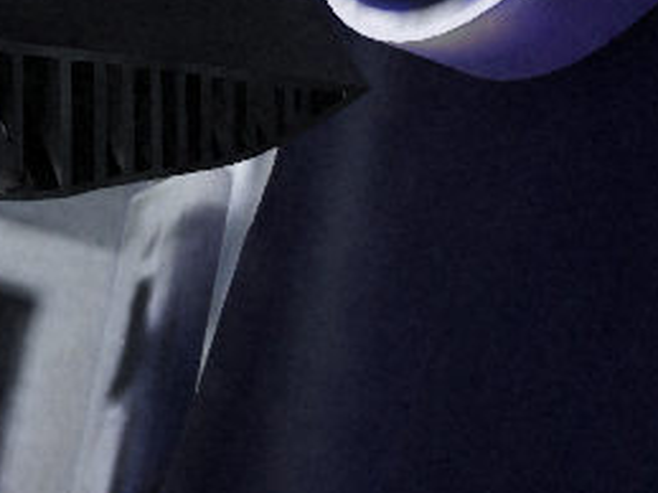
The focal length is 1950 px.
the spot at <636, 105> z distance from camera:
8.6 inches
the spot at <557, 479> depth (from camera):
8.3 inches
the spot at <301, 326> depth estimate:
11.8 inches
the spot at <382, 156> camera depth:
10.6 inches
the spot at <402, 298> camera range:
9.7 inches
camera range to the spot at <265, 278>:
12.8 inches
